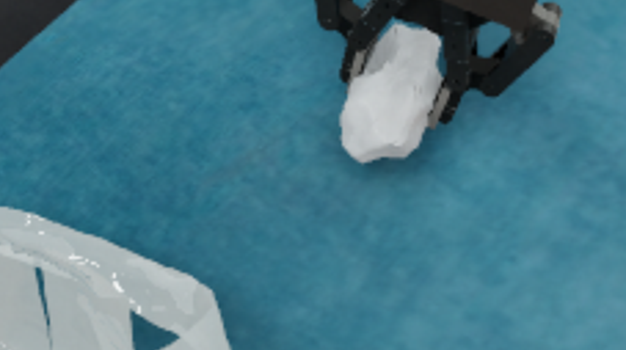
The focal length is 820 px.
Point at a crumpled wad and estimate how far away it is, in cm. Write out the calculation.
Position in the image: (392, 108)
Edge pixels: (353, 81), (432, 110)
Span in the image = √((432 - 353)² + (110 - 81)²) = 84 px
Physical span ≈ 4.7 cm
Depth = focal length · physical span / span in the image = 820 · 4.7 / 84 = 45.9 cm
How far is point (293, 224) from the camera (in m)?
0.467
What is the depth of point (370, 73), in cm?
45.8
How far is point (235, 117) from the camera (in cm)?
51.2
